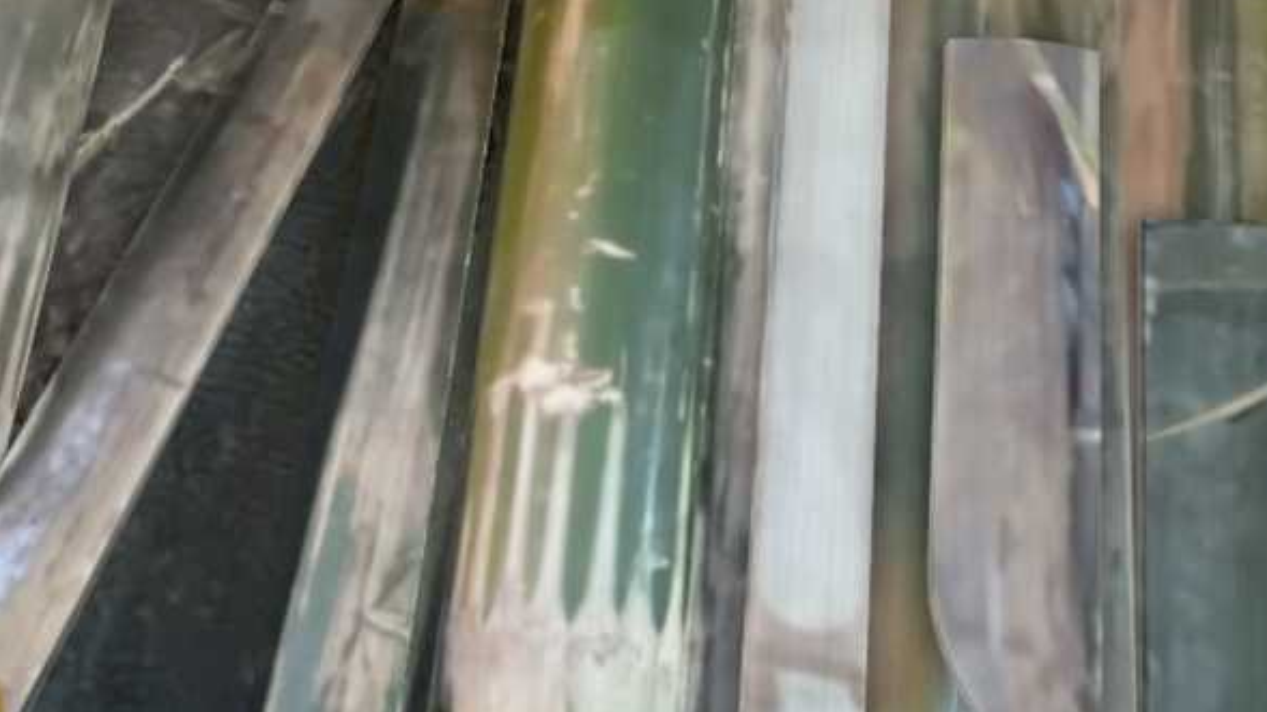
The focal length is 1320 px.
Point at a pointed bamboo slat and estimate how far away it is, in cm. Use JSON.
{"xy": [1027, 521], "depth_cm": 44.2}
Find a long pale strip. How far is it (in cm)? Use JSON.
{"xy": [788, 581], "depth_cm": 43.8}
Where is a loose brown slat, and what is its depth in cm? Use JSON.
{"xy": [102, 444], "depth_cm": 46.3}
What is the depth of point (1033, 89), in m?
0.487
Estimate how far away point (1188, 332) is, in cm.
46.3
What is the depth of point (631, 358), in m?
0.447
